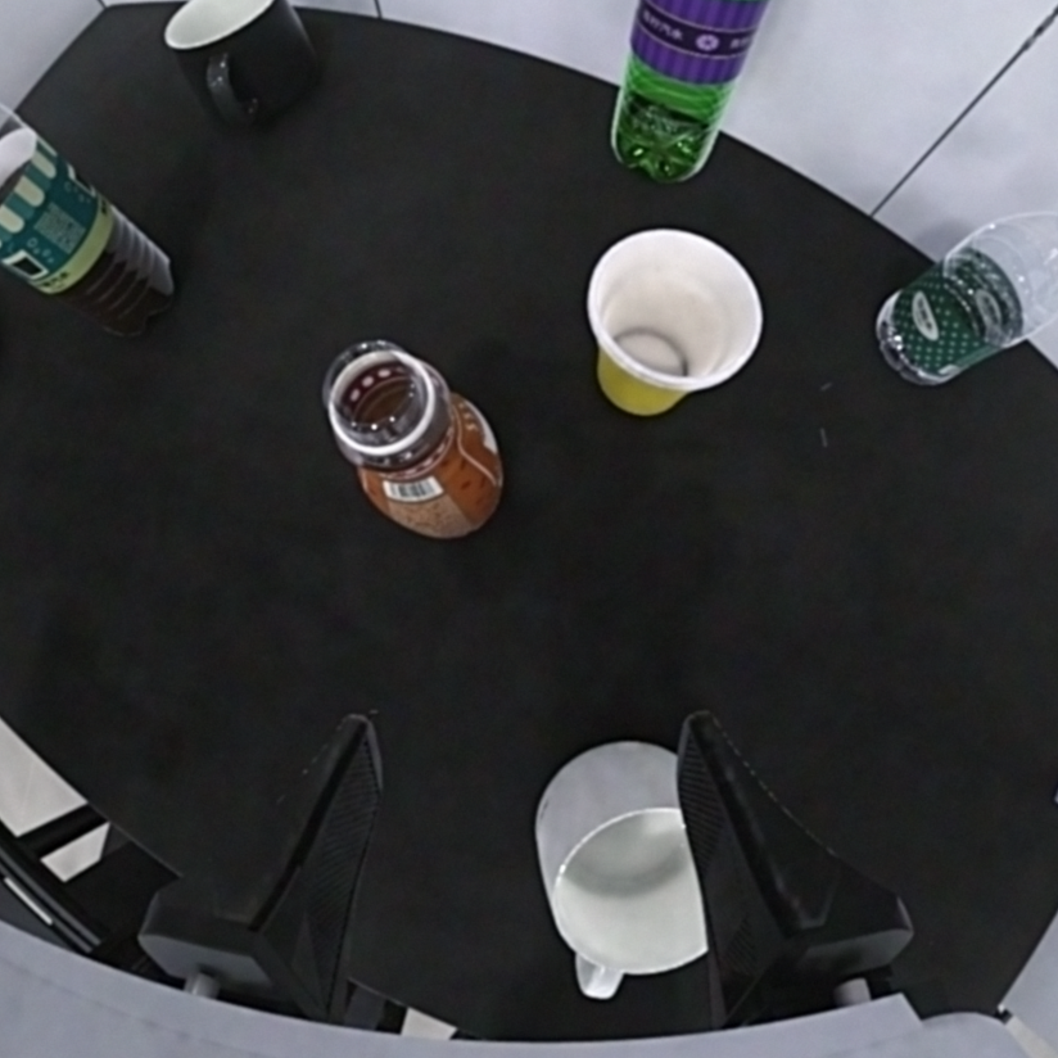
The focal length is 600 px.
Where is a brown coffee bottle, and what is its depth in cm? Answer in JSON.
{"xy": [376, 406], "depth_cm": 20.2}
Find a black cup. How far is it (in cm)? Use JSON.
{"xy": [265, 40], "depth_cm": 24.9}
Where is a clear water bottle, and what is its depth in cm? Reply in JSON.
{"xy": [954, 302], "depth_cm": 23.8}
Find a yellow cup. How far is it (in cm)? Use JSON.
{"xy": [658, 307], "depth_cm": 28.8}
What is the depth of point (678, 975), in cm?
30.8
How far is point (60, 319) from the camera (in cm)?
31.0
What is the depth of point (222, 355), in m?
0.312
